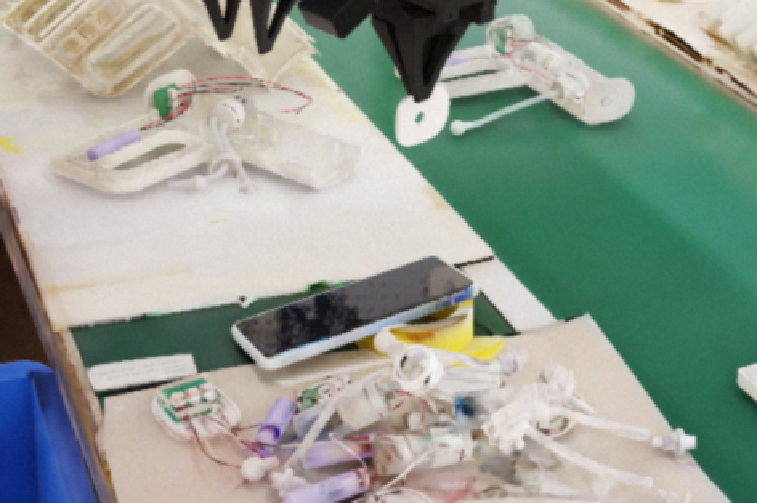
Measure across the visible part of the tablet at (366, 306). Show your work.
True size ≈ 16.7 cm
Opposite edges: (245, 349), (464, 273)
Size in pixels = √((464 − 245)² + (349 − 273)²) = 232 px
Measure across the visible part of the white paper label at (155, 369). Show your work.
True size ≈ 6.9 cm
Opposite edges: (90, 379), (193, 364)
Size in pixels = √((193 − 90)² + (379 − 364)²) = 104 px
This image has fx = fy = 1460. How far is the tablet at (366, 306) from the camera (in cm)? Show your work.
Depth = focal length × true size / size in pixels = 1460 × 16.7 / 232 = 105.1 cm
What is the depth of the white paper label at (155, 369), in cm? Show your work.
Depth = focal length × true size / size in pixels = 1460 × 6.9 / 104 = 96.9 cm
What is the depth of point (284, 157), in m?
1.305
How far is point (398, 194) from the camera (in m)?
1.263
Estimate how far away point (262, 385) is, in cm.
98.3
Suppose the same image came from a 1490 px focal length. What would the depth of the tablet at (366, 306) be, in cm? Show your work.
Depth = focal length × true size / size in pixels = 1490 × 16.7 / 232 = 107.3 cm
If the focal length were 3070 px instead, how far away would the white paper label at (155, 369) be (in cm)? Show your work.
Depth = focal length × true size / size in pixels = 3070 × 6.9 / 104 = 203.7 cm
